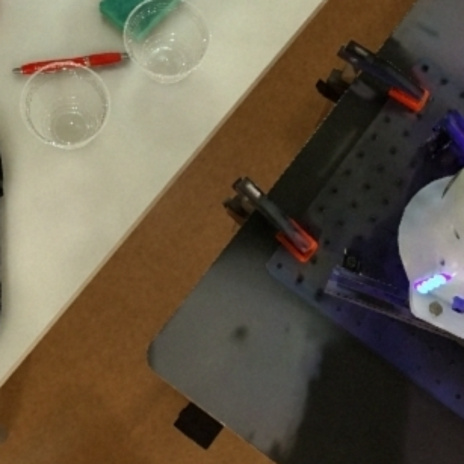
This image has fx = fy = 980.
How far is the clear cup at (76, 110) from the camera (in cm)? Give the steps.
Real span ≈ 9.6 cm
Edge pixels: (24, 84), (105, 125)
Apparent span = √((105 − 24)² + (125 − 84)²) = 91 px
Distance = focal length × real span / apparent span = 980 × 9.6 / 91 = 103.4 cm
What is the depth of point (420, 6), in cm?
110.6
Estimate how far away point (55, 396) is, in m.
1.83
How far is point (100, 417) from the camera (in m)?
1.83
